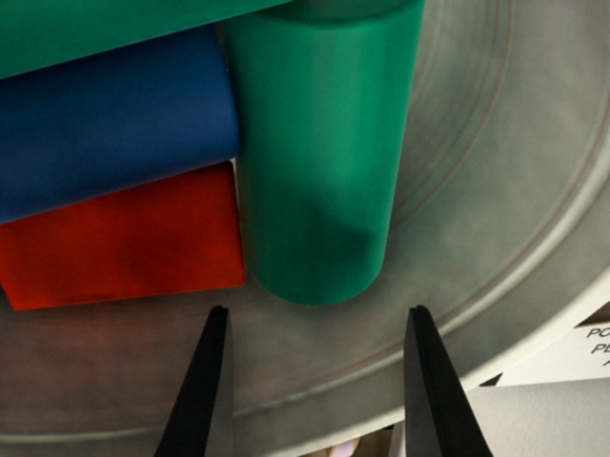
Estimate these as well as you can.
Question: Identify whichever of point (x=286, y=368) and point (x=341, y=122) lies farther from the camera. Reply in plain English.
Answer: Out of point (x=286, y=368) and point (x=341, y=122), the one further from the camera is point (x=286, y=368).

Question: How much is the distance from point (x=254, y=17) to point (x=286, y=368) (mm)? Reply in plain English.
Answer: The direct distance between point (x=254, y=17) and point (x=286, y=368) works out to 84 mm.

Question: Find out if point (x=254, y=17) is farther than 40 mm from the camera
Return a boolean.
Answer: True

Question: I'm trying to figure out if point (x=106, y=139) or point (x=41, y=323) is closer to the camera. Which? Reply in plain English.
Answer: Between point (x=106, y=139) and point (x=41, y=323), the one closer to the camera is point (x=106, y=139).

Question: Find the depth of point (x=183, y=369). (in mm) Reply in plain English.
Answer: The distance from the camera to point (x=183, y=369) is 143 mm.

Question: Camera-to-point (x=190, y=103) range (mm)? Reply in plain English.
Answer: Point (x=190, y=103) lies at roughly 93 mm from the camera.

